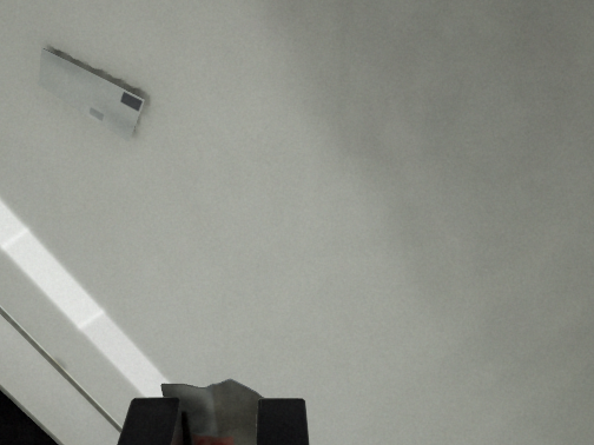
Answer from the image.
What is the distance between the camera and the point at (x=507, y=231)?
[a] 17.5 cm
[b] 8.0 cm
a
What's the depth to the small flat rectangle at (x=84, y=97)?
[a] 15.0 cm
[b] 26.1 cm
a
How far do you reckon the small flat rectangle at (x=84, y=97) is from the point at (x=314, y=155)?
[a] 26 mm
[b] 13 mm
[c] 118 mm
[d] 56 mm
d
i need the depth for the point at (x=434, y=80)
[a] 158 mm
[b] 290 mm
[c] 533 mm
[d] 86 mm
a
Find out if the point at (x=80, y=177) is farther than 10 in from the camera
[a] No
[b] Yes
a
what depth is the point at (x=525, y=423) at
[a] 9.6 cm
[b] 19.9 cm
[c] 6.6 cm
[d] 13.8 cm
b
